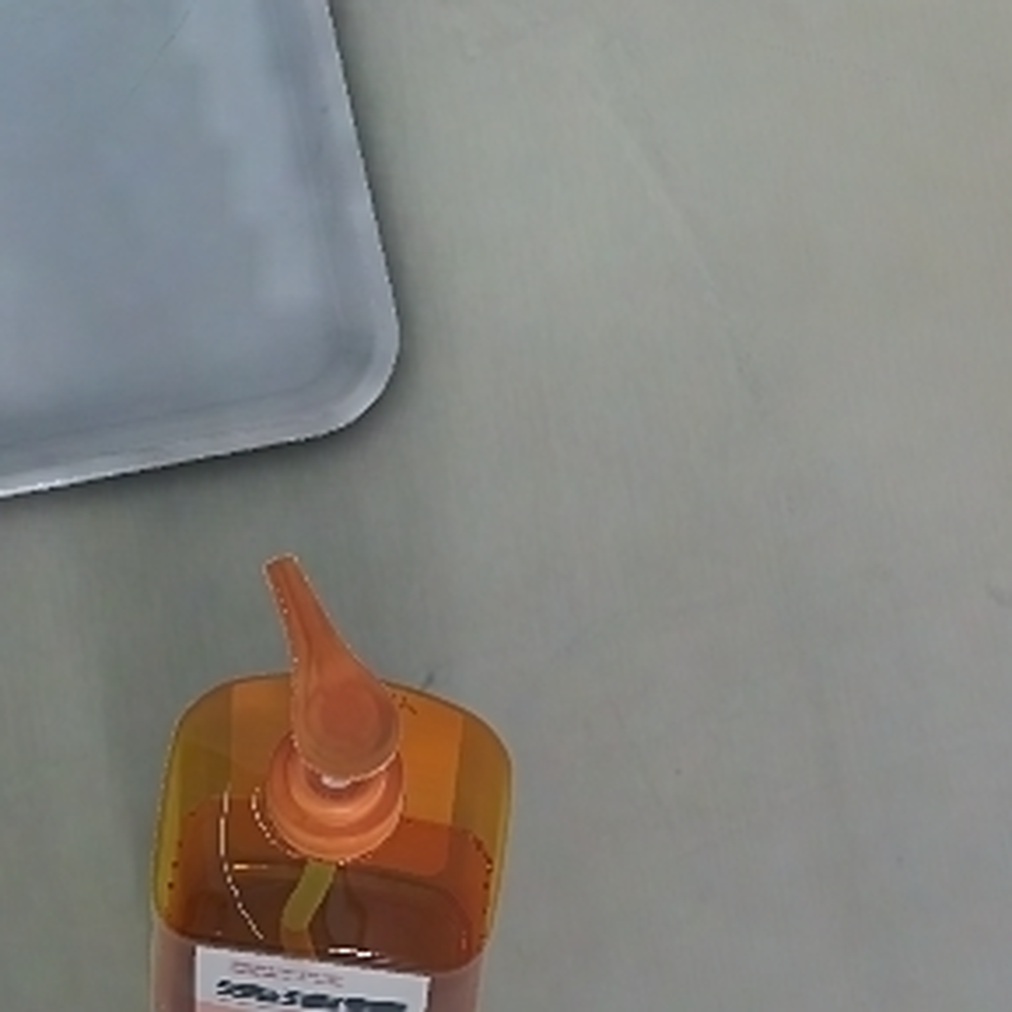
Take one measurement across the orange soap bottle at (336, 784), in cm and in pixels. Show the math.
Physical size: about 9.1 cm
Opposite edges: (164, 784), (511, 784)
Size in pixels = 511 - 164 = 347 px
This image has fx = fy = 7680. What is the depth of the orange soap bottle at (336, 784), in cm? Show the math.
Distance from the camera = focal length * physical size / size in pixels = 7680 * 9.1 / 347 = 201.4 cm
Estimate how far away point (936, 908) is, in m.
2.22
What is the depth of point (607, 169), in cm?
228.8
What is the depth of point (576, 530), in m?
2.25
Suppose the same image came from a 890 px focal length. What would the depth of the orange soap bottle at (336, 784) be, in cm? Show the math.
Distance from the camera = focal length * physical size / size in pixels = 890 * 9.1 / 347 = 23.3 cm
